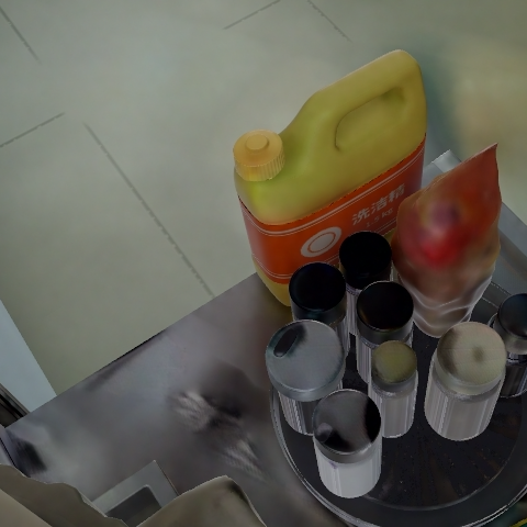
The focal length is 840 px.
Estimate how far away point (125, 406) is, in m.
0.643
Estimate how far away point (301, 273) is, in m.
0.570
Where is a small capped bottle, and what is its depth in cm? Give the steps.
Location: (394, 379)
Edge pixels: (368, 389), (416, 389)
Size in the image = 416 − 368 = 48 px
Actual size ≈ 3.2 cm
Distance from the camera = focal length × actual size ÷ size in the image = 840 × 3.2 ÷ 48 = 56.0 cm
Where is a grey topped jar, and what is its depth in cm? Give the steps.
Location: (292, 355)
Edge pixels: (276, 388), (345, 361)
Size in the image = √((345 − 276)² + (388 − 361)²) = 74 px
Actual size ≈ 4.8 cm
Distance from the camera = focal length × actual size ÷ size in the image = 840 × 4.8 ÷ 74 = 54.5 cm
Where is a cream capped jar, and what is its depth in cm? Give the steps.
Location: (455, 391)
Edge pixels: (429, 369), (499, 392)
Size in the image = √((499 − 429)² + (392 − 369)²) = 74 px
Actual size ≈ 4.8 cm
Distance from the camera = focal length × actual size ÷ size in the image = 840 × 4.8 ÷ 74 = 54.5 cm
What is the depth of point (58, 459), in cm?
62.3
